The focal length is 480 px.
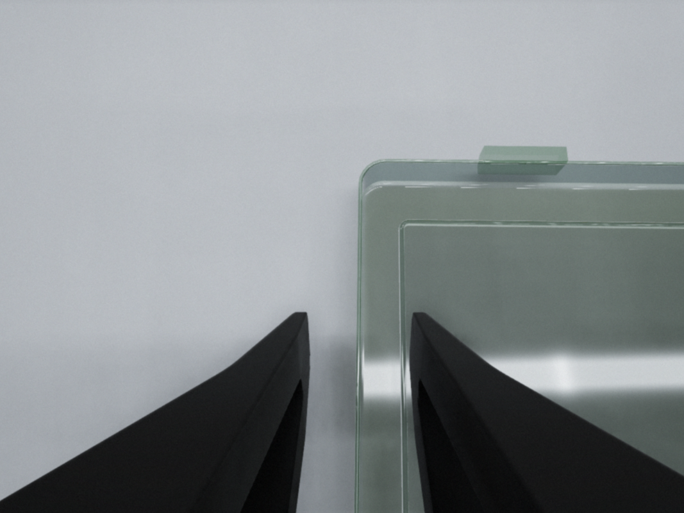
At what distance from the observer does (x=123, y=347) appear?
0.13m

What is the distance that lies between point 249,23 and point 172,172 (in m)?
0.05

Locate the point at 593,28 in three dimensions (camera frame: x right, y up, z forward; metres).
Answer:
(0.073, 0.066, 0.136)

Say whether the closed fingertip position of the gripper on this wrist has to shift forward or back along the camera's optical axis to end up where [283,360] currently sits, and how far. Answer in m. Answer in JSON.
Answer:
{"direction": "back", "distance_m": 0.033}

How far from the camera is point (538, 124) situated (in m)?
0.13

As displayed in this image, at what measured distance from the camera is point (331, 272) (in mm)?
129

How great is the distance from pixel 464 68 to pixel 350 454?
0.11 m

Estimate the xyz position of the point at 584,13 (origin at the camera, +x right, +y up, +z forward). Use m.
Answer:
(0.071, 0.071, 0.137)

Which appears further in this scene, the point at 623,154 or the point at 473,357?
the point at 623,154

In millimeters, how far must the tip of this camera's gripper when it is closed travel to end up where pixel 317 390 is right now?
28

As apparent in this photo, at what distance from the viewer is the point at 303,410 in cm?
9.4

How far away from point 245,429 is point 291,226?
0.08 m

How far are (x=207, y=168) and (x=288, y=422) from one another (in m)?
0.08

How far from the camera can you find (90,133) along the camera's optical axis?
0.447 ft

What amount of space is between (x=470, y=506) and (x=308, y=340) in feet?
0.14

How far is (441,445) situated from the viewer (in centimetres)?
8.6

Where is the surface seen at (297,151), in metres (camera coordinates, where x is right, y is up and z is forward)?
(-0.012, 0.029, 0.134)

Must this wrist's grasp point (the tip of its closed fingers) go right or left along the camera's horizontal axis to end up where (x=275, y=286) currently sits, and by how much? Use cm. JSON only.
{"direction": "left", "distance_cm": 2.2}

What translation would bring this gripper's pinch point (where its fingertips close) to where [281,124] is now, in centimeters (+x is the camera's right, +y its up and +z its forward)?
(-2.1, 5.5, 3.0)

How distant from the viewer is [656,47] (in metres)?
0.14

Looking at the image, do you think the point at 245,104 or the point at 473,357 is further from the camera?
the point at 245,104

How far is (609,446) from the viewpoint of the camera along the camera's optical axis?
0.152 feet

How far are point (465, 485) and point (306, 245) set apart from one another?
71 millimetres

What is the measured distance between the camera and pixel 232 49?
13.8 cm
